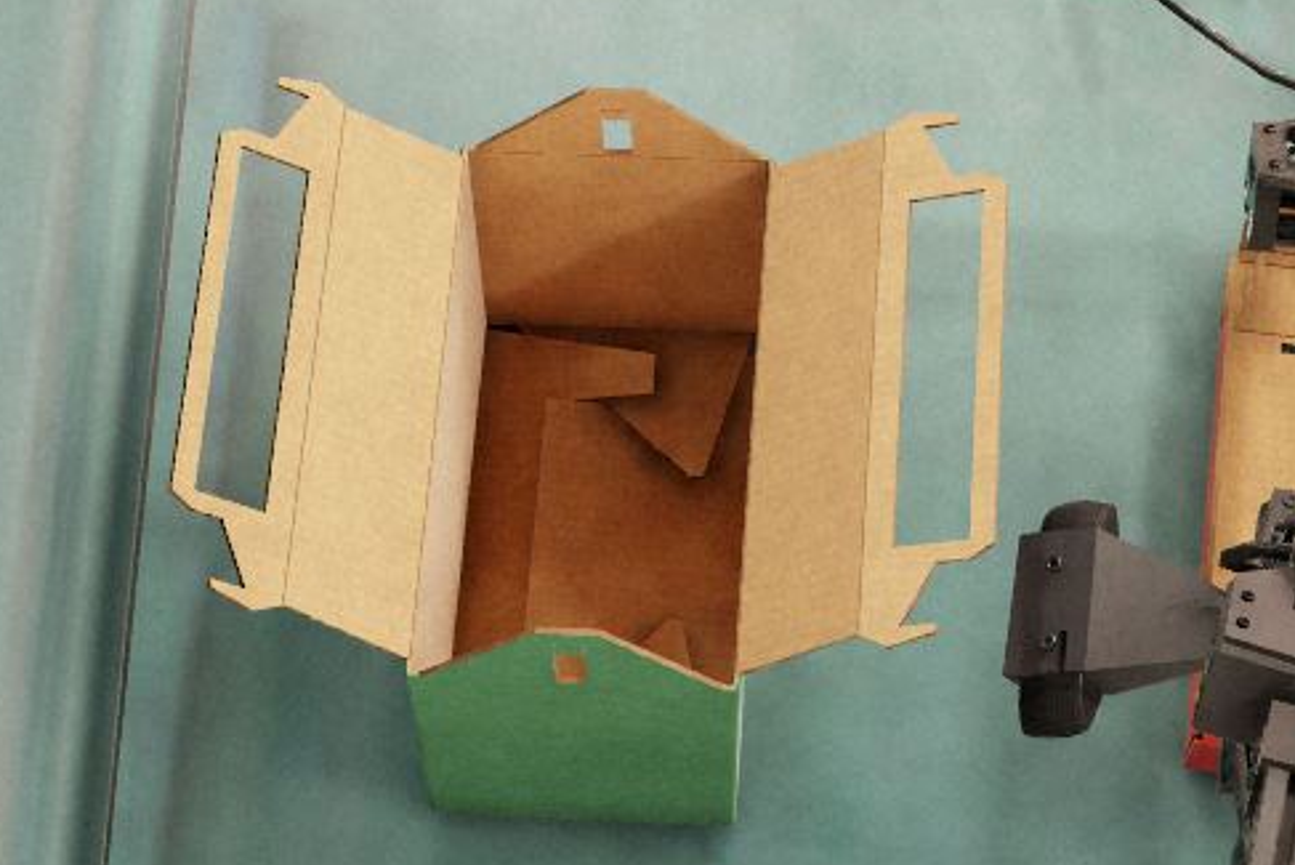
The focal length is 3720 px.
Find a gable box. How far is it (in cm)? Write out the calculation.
Position in the image: (434, 459)
Edges: (568, 819), (602, 87)
Apparent size = √((602 - 568)² + (819 - 87)²) = 733 px
True size ≈ 29.6 cm
Depth = focal length × true size / apparent size = 3720 × 29.6 / 733 = 150.2 cm
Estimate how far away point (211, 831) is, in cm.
152.6
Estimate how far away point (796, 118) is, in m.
1.661
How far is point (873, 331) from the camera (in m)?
1.388
